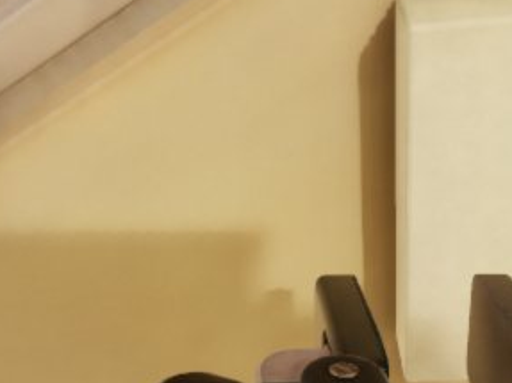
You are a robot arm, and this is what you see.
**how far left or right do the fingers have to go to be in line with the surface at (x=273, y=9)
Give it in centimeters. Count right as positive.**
-2.3

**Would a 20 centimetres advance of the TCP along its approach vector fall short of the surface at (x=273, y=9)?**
no

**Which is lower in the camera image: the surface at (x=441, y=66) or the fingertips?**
the fingertips

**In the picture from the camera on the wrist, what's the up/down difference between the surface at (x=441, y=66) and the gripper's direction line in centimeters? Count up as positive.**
4.0

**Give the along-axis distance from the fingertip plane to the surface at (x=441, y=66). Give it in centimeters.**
5.7

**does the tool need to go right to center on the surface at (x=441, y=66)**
yes

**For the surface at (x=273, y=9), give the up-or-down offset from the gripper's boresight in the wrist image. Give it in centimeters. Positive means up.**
5.2

